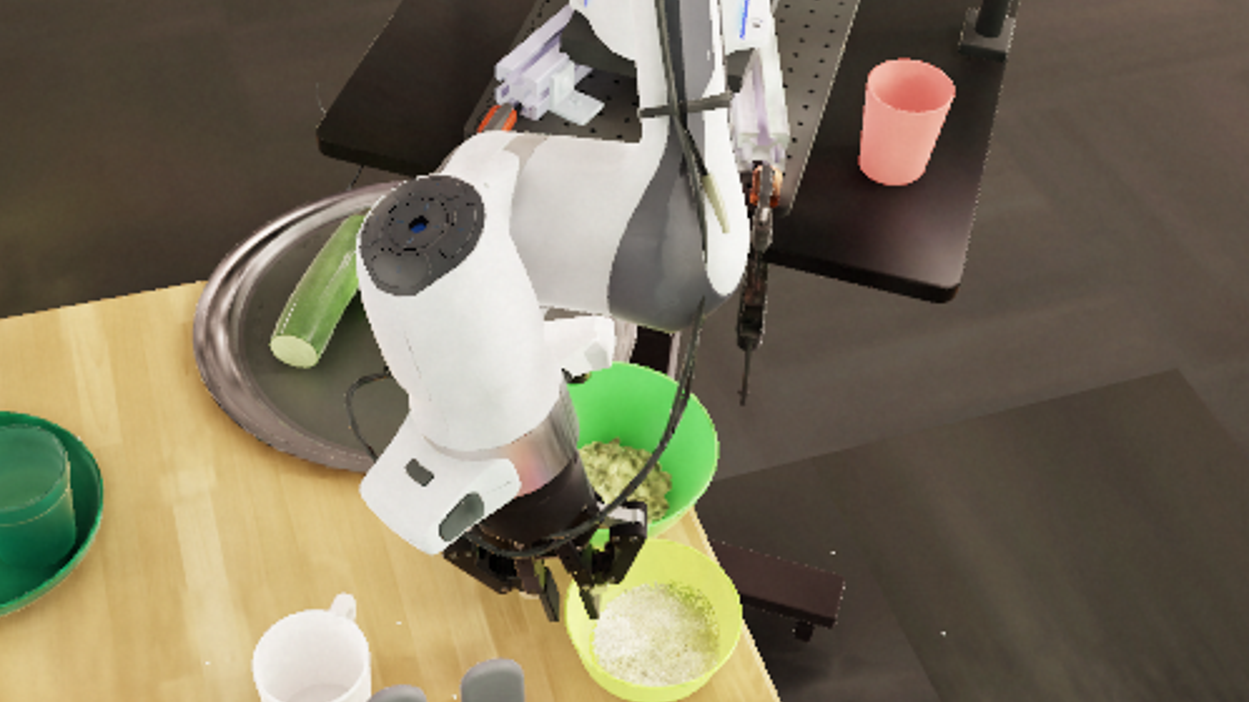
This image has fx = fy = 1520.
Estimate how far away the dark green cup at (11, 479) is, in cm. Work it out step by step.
Real size ~ 10.0 cm
Edges: (6, 426), (20, 568)
Size in pixels = sqrt((20 - 6)**2 + (568 - 426)**2) = 143 px
Distance = focal length * real size / size in pixels = 1520 * 10.0 / 143 = 106.3 cm
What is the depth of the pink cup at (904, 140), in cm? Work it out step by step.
Real size ~ 11.0 cm
Edges: (900, 185), (912, 60)
Size in pixels = sqrt((912 - 900)**2 + (185 - 60)**2) = 126 px
Distance = focal length * real size / size in pixels = 1520 * 11.0 / 126 = 132.7 cm
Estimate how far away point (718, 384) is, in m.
2.233
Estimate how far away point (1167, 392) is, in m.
2.263
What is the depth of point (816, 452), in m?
2.158
